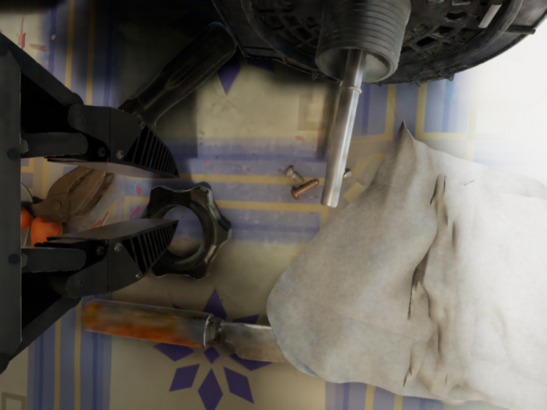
- claw alignment to the orange handled knife located at (174,326) (inches): 0.0 right / 3.4 down
- the dark grey screwdriver located at (189,67) offset from gripper (L/R) (inches): 0.5 right
- forward TCP travel left to the dark grey screwdriver located at (189,67) (inches): 0.6
- depth reading for the black plastic lock nut located at (164,198) (inches): 8.2
- the point at (524,112) vs the point at (68,182) nearest fingers: point at (68,182)
- the point at (144,2) L-R distance from jaws (inches): 1.2 left
- fingertips to the orange handled knife located at (174,326) along approach axis (inches): 0.7
